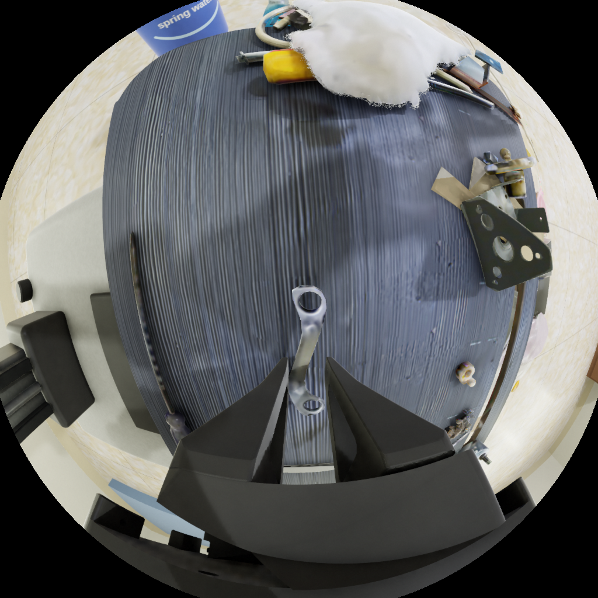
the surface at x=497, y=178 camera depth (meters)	0.099
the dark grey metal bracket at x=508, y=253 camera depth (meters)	0.109
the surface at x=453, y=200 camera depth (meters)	0.106
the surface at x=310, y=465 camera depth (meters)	0.158
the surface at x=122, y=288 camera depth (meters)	0.122
